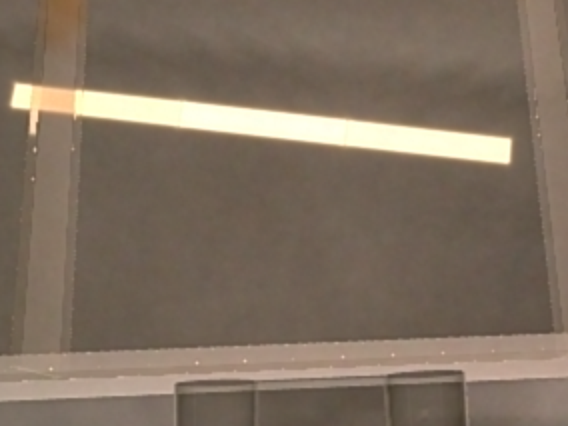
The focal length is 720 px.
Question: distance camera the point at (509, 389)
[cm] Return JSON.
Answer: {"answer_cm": 10.1}

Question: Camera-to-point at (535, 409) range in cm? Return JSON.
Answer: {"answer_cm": 10.0}

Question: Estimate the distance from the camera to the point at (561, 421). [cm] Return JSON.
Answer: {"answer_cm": 9.9}

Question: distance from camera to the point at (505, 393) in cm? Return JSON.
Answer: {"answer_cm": 10.1}

